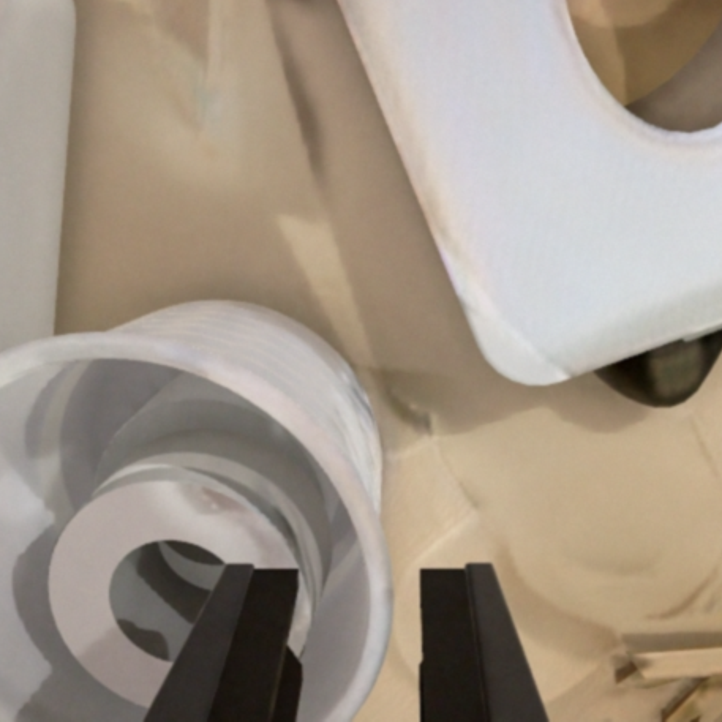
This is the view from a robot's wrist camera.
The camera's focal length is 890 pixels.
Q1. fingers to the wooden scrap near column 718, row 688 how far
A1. 131 mm

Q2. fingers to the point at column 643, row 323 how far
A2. 87 mm

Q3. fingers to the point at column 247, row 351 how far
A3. 58 mm

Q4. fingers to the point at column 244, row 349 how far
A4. 58 mm

